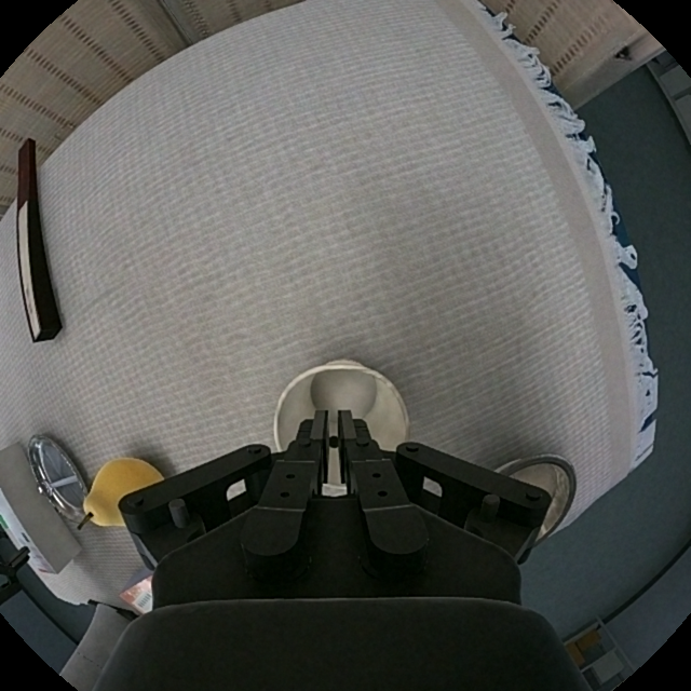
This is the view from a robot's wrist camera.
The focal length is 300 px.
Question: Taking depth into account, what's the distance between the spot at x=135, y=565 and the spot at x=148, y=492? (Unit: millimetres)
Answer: About 432 millimeters.

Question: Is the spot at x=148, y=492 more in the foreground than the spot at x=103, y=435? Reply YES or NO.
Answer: YES.

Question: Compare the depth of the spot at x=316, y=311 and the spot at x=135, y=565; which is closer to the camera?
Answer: The spot at x=316, y=311.

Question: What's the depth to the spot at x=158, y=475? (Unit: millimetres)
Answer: About 235 millimeters.

